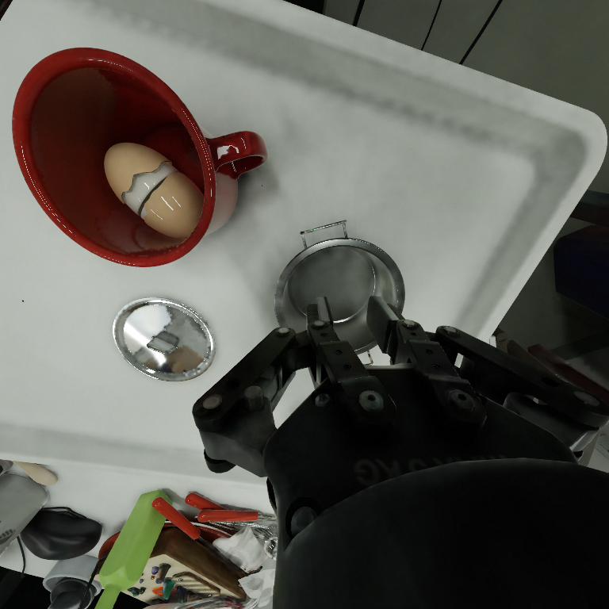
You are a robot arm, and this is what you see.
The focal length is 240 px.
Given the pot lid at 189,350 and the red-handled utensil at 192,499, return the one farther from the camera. red-handled utensil
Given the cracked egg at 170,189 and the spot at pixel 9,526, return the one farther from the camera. spot at pixel 9,526
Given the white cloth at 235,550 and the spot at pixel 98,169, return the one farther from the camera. white cloth at 235,550
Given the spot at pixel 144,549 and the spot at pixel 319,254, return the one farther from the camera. spot at pixel 144,549
